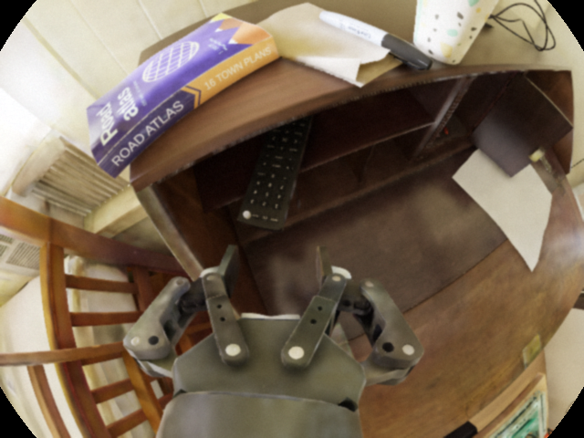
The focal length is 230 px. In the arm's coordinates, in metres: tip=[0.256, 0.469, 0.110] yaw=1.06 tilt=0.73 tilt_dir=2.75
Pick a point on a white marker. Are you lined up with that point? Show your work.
White marker: pixel (342, 22)
Going straight down, the gripper lands at: (298, 270)
Offset right in the picture: about 0.070 m
Offset up in the picture: about 0.223 m
Picture right, in the arm's axes = (cos(yaw), sin(yaw)) = (cos(1.06), sin(1.06)) = (0.489, 0.872)
Picture up, in the arm's axes = (-sin(yaw), cos(yaw)) = (-0.872, 0.489)
Move = offset right * picture right + offset up * picture up = 0.070 * (0.489, 0.872) + 0.223 * (-0.872, 0.489) = (-0.160, 0.170) m
Target = tip + move = (0.256, 0.469) + (-0.160, 0.170) = (0.096, 0.639) m
Length of the move = sqrt((-0.160)^2 + 0.170^2) = 0.233 m
Lined up (within 0.02 m)? 0.233 >= 0.02, so no
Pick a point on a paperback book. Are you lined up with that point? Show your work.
Paperback book: pixel (171, 68)
Going straight down, the gripper lands at: (298, 270)
Offset right in the picture: about -0.092 m
Offset up in the picture: about 0.149 m
Picture right, in the arm's axes = (cos(yaw), sin(yaw)) = (cos(1.06), sin(1.06)) = (0.489, 0.872)
Picture up, in the arm's axes = (-sin(yaw), cos(yaw)) = (-0.872, 0.489)
Move = offset right * picture right + offset up * picture up = -0.092 * (0.489, 0.872) + 0.149 * (-0.872, 0.489) = (-0.175, -0.007) m
Target = tip + move = (0.256, 0.469) + (-0.175, -0.007) = (0.081, 0.462) m
Length of the move = sqrt((-0.175)^2 + (-0.007)^2) = 0.175 m
Lined up (within 0.02 m)? 0.175 >= 0.02, so no
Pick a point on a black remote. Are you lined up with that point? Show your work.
Black remote: pixel (270, 171)
Going straight down, the gripper lands at: (298, 270)
Offset right in the picture: about -0.018 m
Offset up in the picture: about 0.098 m
Picture right, in the arm's axes = (cos(yaw), sin(yaw)) = (cos(1.06), sin(1.06)) = (0.489, 0.872)
Picture up, in the arm's axes = (-sin(yaw), cos(yaw)) = (-0.872, 0.489)
Move = offset right * picture right + offset up * picture up = -0.018 * (0.489, 0.872) + 0.098 * (-0.872, 0.489) = (-0.094, 0.032) m
Target = tip + move = (0.256, 0.469) + (-0.094, 0.032) = (0.162, 0.501) m
Length of the move = sqrt((-0.094)^2 + 0.032^2) = 0.099 m
Lined up (within 0.02 m)? 0.099 >= 0.02, so no
